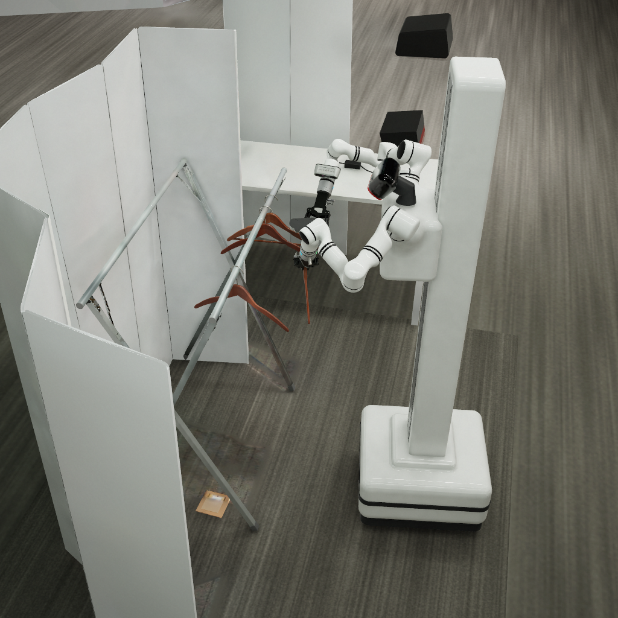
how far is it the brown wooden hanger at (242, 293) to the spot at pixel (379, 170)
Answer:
0.70 m
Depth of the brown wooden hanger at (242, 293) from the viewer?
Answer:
3.11 m
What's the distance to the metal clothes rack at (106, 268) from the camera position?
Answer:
3.03 m
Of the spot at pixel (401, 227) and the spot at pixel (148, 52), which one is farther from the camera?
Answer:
The spot at pixel (148, 52)
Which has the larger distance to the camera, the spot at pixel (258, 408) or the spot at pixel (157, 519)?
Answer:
The spot at pixel (258, 408)
